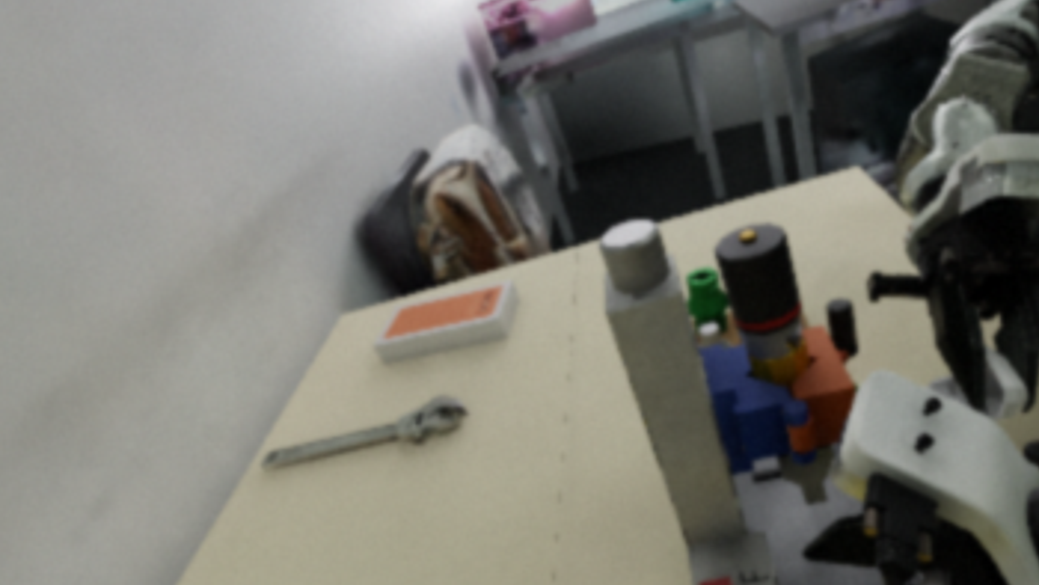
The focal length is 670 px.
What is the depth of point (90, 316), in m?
0.642
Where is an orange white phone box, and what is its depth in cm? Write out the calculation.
Pixel: (417, 325)
Edges: (377, 339), (516, 307)
Size in pixels = sqrt((516 - 377)^2 + (339 - 307)^2) = 143 px
Real size: about 18.9 cm
Depth = focal length * real size / size in pixels = 670 * 18.9 / 143 = 88.6 cm
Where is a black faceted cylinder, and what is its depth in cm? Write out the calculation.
Pixel: (752, 247)
Edges: (745, 225), (779, 359)
Size in pixels = sqrt((779 - 745)^2 + (359 - 225)^2) = 138 px
Real size: about 6.9 cm
Depth = focal length * real size / size in pixels = 670 * 6.9 / 138 = 33.5 cm
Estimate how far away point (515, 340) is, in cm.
82.7
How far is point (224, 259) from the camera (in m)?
0.851
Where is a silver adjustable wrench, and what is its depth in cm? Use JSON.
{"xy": [431, 426], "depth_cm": 70.3}
